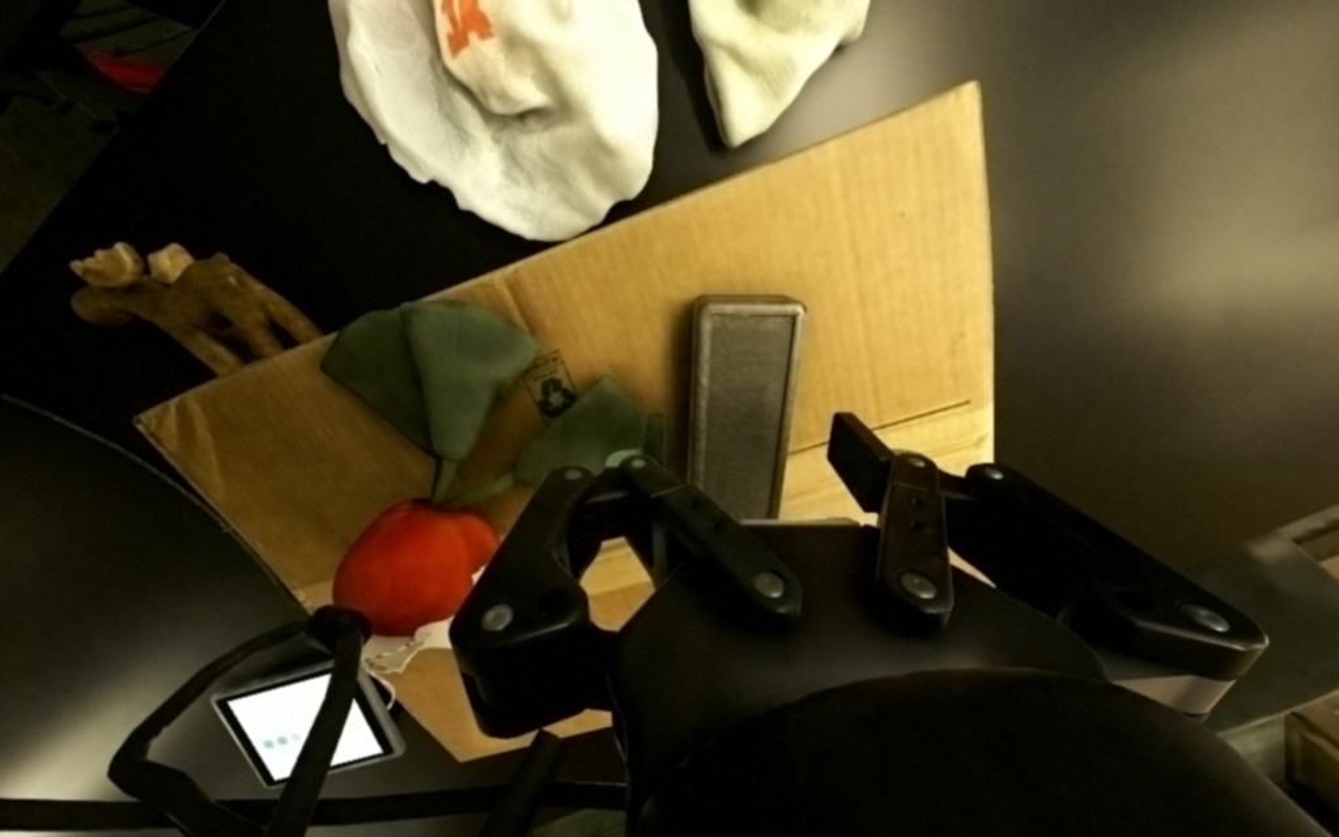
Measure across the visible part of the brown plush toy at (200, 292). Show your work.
Actual size ~ 10.0 cm
Endpoints: (179, 342), (217, 252)
Size in the image = sqrt((217 - 179)**2 + (342 - 252)**2) = 98 px
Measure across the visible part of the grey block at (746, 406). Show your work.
Actual size ~ 5.0 cm
Endpoints: (690, 404), (793, 408)
Size in the image = sqrt((793 - 690)**2 + (408 - 404)**2) = 103 px
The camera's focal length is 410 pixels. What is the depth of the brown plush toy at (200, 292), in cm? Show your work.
Distance = focal length * actual size / size in the image = 410 * 10.0 / 98 = 41.8 cm
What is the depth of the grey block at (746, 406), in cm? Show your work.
Distance = focal length * actual size / size in the image = 410 * 5.0 / 103 = 19.9 cm
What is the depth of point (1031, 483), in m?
0.110
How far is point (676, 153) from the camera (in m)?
0.409
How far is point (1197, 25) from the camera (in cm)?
37.6
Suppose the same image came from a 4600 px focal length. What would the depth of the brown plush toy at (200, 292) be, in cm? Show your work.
Distance = focal length * actual size / size in the image = 4600 * 10.0 / 98 = 469.4 cm
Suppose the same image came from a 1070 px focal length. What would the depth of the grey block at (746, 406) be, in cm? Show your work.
Distance = focal length * actual size / size in the image = 1070 * 5.0 / 103 = 51.9 cm
